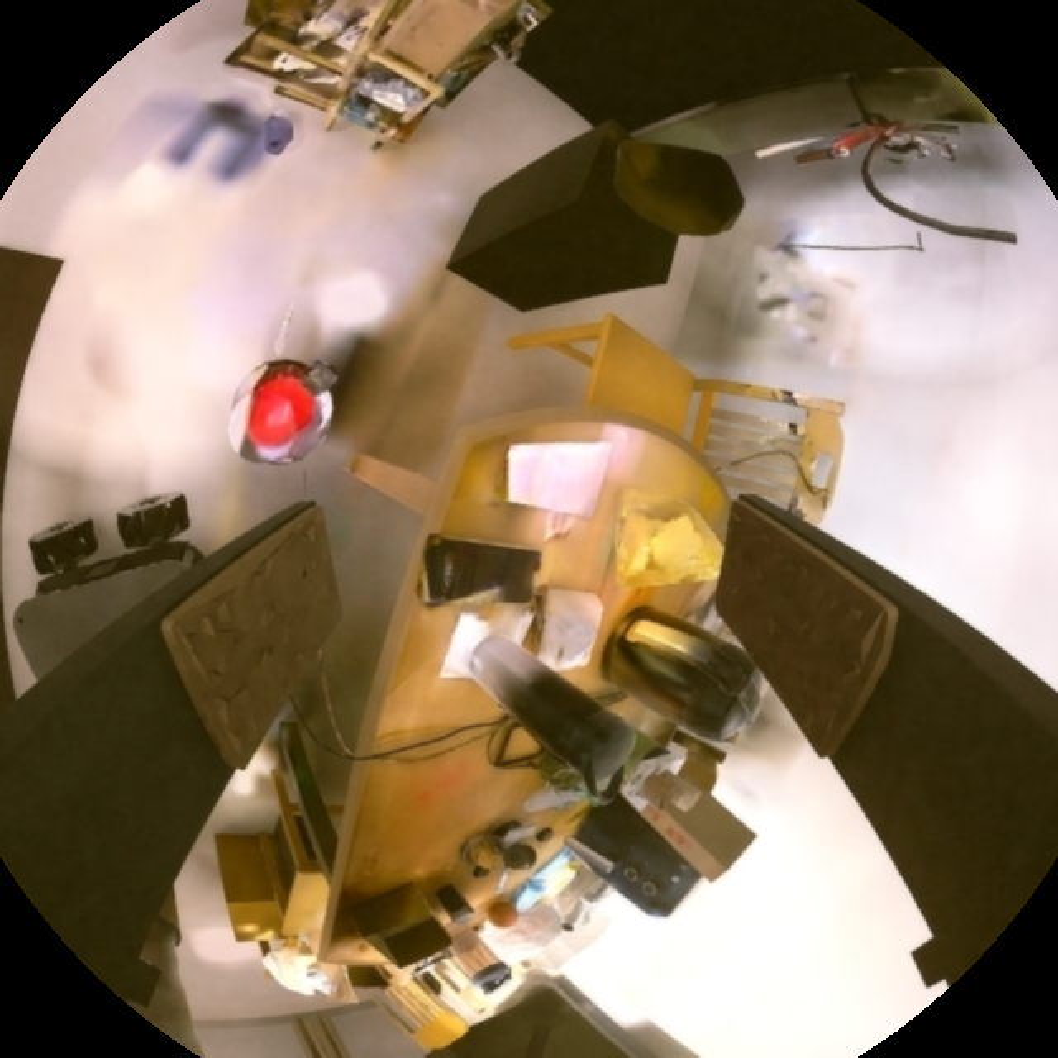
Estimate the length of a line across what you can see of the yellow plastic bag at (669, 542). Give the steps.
Real size ≈ 11.9 cm
Opposite edges: (669, 495), (669, 583)
Size in pixels = 583 - 495 = 88 px
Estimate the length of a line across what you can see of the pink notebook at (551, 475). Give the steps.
Real size ≈ 8.0 cm
Opposite edges: (546, 508), (558, 443)
Size in pixels = √((558 - 546)² + (508 - 443)²) = 66 px
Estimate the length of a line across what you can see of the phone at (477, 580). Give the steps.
Real size ≈ 7.2 cm
Opposite edges: (474, 603), (483, 540)
Size in pixels = √((483 - 474)² + (603 - 540)²) = 64 px
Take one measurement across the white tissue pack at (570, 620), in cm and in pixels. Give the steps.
Real size ≈ 10.9 cm
Opposite edges: (561, 669), (576, 591)
Size in pixels = √((576 - 561)² + (669 - 591)²) = 79 px
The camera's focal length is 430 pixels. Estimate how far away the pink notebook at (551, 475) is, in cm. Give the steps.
Depth = focal length · real size / size in pixels = 430 · 8.0 / 66 = 52.1 cm
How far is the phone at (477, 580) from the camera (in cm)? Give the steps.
Depth = focal length · real size / size in pixels = 430 · 7.2 / 64 = 48.4 cm
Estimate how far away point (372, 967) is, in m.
0.741
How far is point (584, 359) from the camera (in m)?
1.214
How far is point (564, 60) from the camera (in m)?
0.846
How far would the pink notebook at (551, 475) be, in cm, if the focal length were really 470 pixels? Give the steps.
Depth = focal length · real size / size in pixels = 470 · 8.0 / 66 = 57.0 cm
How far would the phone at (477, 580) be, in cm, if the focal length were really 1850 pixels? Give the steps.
Depth = focal length · real size / size in pixels = 1850 · 7.2 / 64 = 208.1 cm
